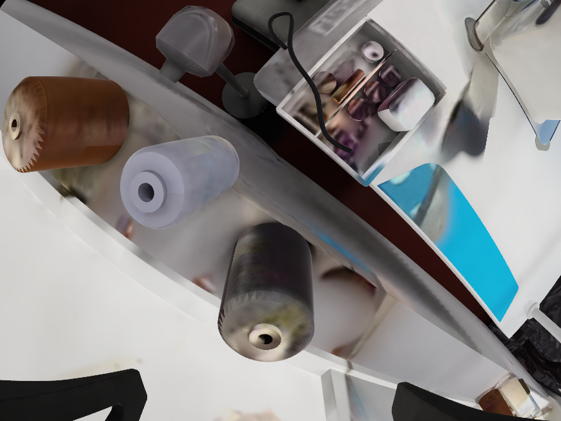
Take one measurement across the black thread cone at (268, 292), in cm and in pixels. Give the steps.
Real size ~ 5.8 cm
Endpoints: (222, 292), (313, 292)
Apparent size = 313 - 222 = 91 px
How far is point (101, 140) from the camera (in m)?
0.157
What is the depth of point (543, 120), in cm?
19.0
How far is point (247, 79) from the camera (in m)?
0.845
